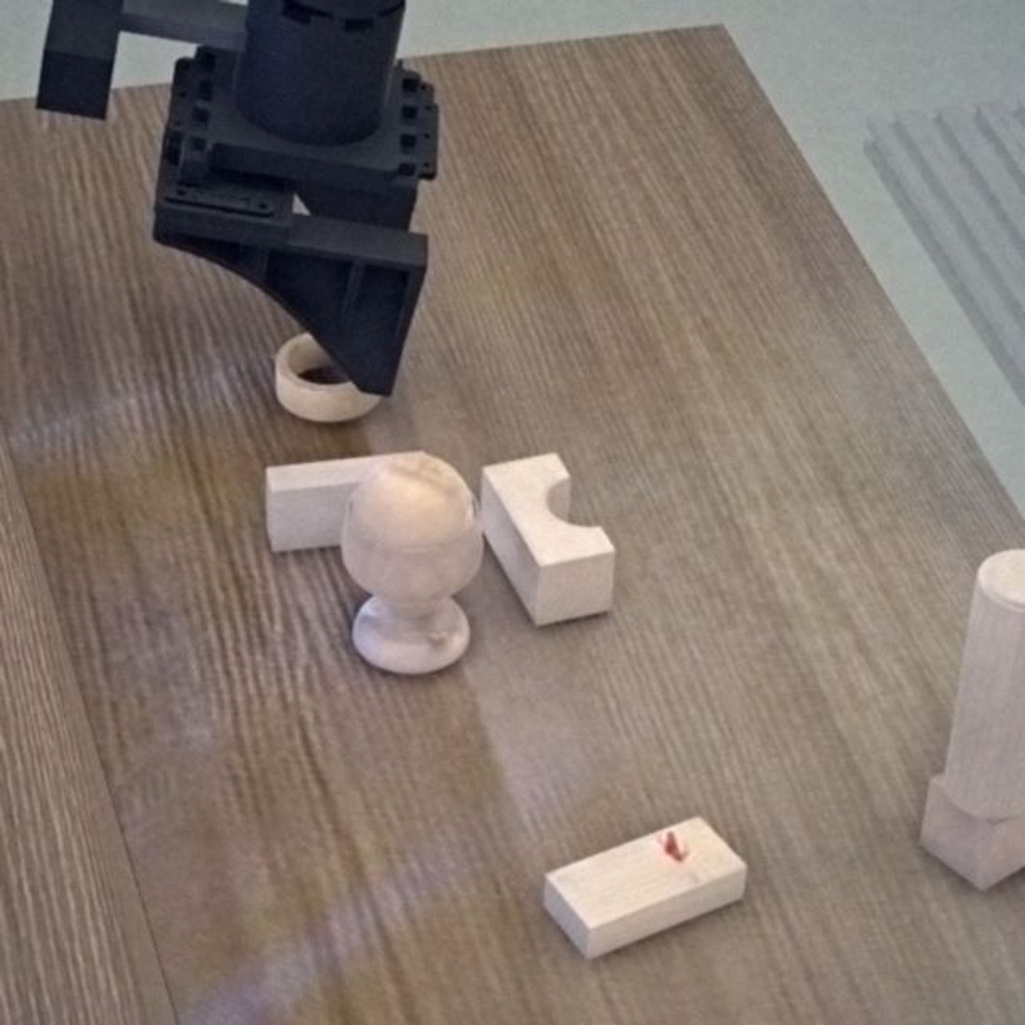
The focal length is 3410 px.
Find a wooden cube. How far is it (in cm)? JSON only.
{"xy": [984, 844], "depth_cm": 112.9}
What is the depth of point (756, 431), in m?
1.340
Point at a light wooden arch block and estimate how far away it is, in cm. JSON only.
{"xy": [511, 495], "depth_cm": 125.3}
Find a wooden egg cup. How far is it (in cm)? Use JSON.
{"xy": [396, 610], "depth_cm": 121.1}
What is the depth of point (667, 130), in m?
1.515
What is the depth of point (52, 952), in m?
0.920
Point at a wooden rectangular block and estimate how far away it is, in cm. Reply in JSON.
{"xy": [671, 876], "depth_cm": 111.9}
